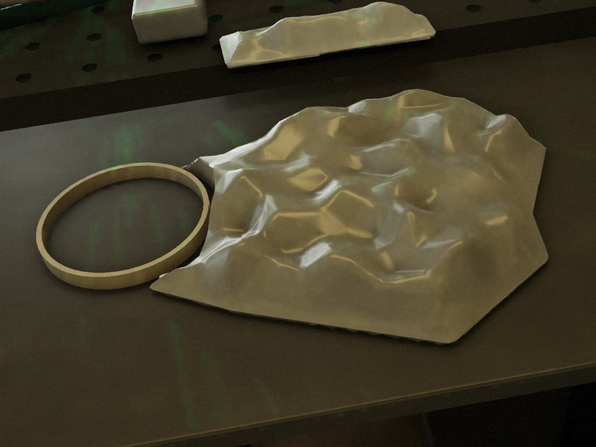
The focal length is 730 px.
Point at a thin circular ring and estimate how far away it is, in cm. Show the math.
Pixel: (96, 281)
Edge pixels: (40, 253), (208, 198)
Size in the image = sqrt((208 - 40)^2 + (253 - 198)^2) = 177 px
Physical size ≈ 5.1 cm
Depth = focal length * physical size / size in the image = 730 * 5.1 / 177 = 21.0 cm
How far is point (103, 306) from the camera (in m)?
0.201
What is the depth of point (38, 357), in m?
0.189
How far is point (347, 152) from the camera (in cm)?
22.1
